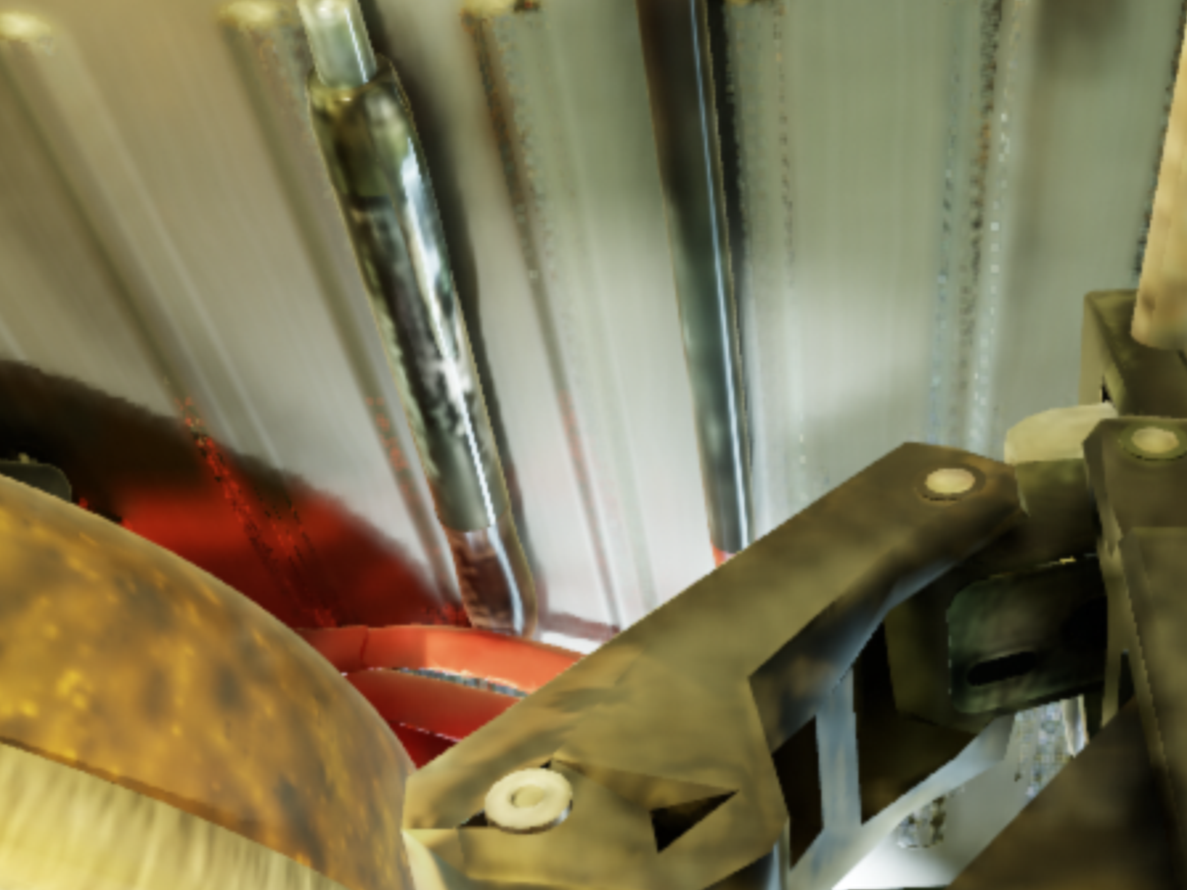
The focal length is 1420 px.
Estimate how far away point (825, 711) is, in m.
0.104
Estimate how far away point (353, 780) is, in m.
0.199
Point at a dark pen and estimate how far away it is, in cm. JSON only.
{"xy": [353, 117], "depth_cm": 16.5}
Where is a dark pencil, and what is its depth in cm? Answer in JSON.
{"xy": [708, 380], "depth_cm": 20.5}
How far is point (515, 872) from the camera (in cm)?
8.1
